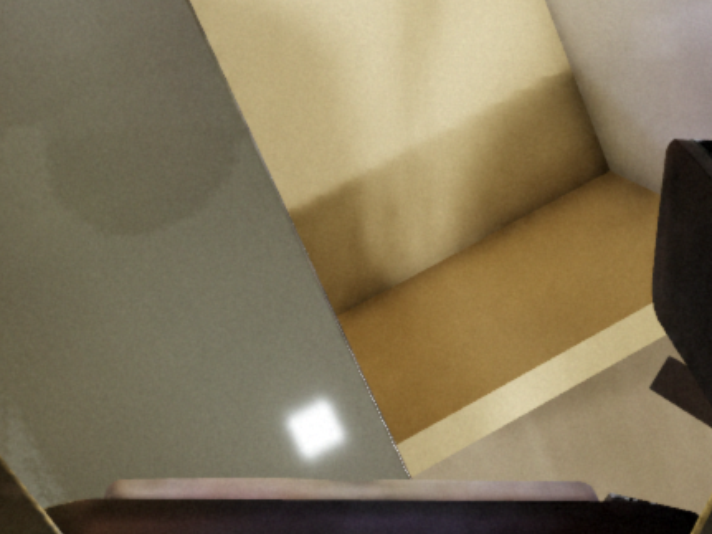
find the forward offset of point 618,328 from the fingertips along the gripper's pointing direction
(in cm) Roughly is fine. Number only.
19
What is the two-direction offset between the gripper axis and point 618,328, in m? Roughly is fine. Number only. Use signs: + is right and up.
(0.10, -0.12)
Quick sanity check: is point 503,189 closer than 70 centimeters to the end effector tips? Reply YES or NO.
YES
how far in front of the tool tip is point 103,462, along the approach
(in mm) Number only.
78
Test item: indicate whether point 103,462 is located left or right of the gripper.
left
